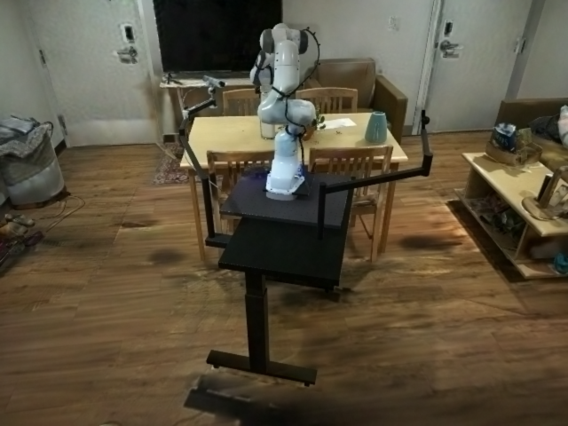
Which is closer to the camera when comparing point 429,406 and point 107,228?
point 429,406

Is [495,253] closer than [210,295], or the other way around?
[210,295]

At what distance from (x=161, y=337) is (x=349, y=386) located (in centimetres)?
102.2

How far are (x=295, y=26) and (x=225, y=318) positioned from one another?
112.06 inches

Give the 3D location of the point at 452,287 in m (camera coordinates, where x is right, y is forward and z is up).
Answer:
(1.031, 2.626, -0.460)

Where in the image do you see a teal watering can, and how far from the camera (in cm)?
[373, 136], 261.8 cm

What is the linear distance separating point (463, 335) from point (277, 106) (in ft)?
5.162

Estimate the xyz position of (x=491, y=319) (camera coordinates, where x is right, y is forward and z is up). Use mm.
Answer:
(1168, 2414, -598)

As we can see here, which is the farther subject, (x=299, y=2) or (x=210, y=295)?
(x=299, y=2)

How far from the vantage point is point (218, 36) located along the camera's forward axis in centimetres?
373.4

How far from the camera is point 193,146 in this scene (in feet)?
8.581

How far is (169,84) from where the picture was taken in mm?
3801

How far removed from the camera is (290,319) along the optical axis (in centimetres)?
242.0

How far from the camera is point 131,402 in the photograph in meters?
1.993

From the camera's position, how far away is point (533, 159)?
3.079 meters

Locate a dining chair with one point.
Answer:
[315, 94]

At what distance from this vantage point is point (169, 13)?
3612 mm

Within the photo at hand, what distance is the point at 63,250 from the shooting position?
116.18 inches

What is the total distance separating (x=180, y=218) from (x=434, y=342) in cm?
198.4
